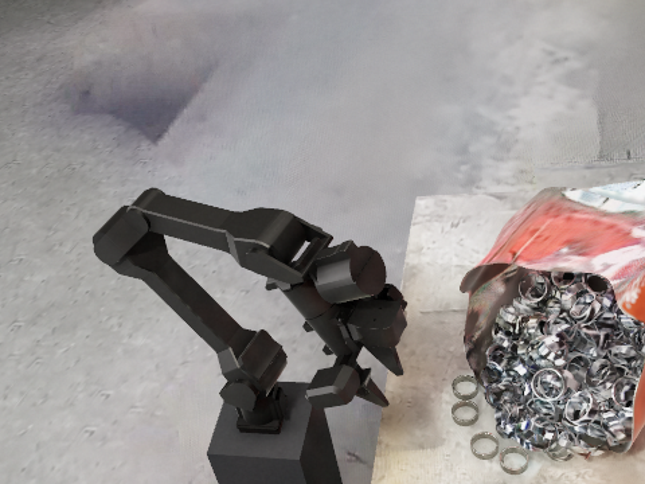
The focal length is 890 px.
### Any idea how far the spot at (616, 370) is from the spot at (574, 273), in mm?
155

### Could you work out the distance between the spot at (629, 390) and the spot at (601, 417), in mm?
54

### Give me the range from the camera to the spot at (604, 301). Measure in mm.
1214

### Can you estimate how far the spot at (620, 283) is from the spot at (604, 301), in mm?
164

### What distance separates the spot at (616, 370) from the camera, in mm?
1192

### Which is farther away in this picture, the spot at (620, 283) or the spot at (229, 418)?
spot at (229, 418)

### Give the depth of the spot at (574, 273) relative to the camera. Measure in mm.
1277

